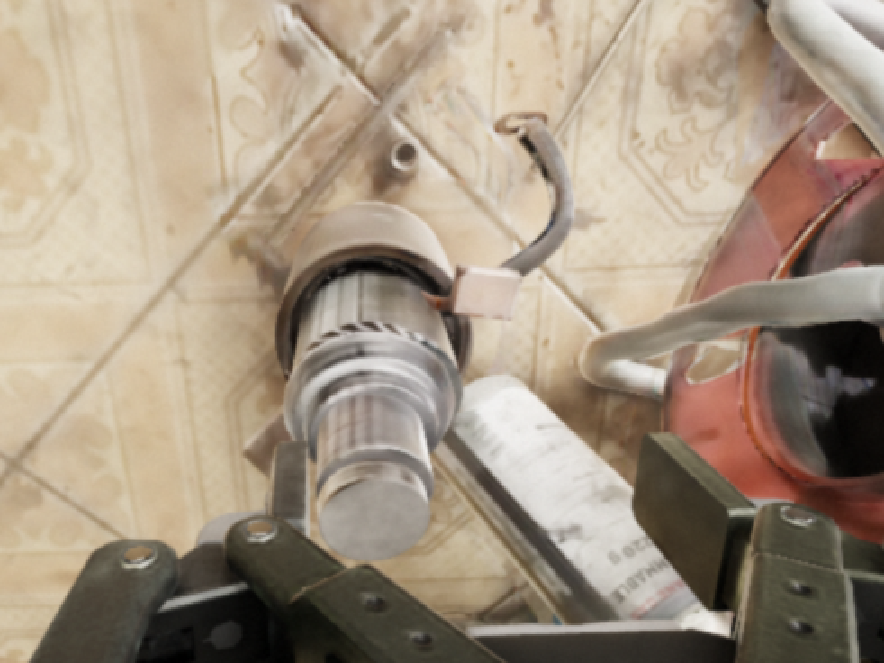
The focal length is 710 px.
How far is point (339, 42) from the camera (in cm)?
33.1
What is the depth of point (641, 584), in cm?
28.2
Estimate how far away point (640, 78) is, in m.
0.34
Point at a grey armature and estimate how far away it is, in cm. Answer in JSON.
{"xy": [362, 418], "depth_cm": 20.3}
